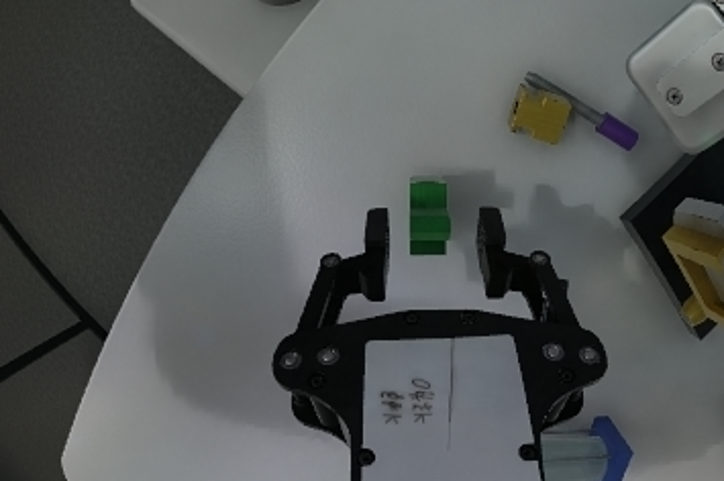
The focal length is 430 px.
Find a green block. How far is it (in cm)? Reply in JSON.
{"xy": [435, 217], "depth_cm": 16.8}
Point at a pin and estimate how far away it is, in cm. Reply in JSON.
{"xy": [608, 127], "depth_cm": 23.0}
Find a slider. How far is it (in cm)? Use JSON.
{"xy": [543, 117], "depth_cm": 22.1}
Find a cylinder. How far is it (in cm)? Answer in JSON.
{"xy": [608, 457], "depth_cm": 23.2}
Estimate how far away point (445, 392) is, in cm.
10.0
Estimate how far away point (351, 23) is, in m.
0.235
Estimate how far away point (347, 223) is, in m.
0.251
